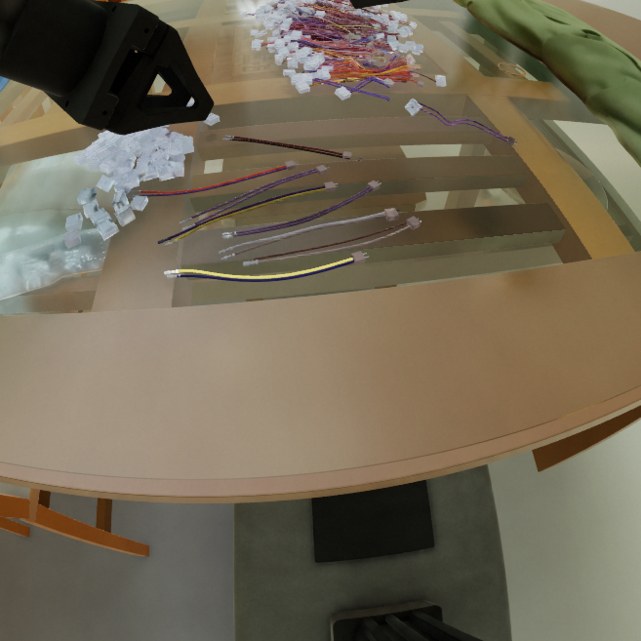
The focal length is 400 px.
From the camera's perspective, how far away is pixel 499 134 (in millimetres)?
253

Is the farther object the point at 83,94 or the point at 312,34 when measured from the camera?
the point at 312,34

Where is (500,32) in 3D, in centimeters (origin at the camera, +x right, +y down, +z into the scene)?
(25.4, -36.3, 39.2)

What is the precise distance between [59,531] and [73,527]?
0.039 m

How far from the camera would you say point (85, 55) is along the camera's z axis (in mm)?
138

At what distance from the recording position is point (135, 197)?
0.682ft

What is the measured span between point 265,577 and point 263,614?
0.222ft

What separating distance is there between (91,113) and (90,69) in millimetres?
28

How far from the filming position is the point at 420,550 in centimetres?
59.4

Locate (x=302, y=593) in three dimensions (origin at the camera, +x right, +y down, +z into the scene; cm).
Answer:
(-1.6, 45.2, 55.4)

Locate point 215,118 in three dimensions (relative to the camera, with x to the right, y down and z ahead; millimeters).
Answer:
(-76, -146, 256)

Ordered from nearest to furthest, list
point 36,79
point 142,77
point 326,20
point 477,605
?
point 36,79, point 142,77, point 326,20, point 477,605

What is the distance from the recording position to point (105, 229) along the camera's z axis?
193 millimetres

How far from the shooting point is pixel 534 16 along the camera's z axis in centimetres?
37.1

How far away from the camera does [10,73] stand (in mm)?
123

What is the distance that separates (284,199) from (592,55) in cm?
36.6

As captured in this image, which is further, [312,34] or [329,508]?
[329,508]

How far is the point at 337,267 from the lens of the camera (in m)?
0.187

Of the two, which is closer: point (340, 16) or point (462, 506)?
point (340, 16)

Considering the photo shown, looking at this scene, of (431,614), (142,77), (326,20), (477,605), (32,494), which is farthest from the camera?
(477,605)

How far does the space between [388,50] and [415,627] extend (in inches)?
27.11

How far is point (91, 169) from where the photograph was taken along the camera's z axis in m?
0.230

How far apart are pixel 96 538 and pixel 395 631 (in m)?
0.474
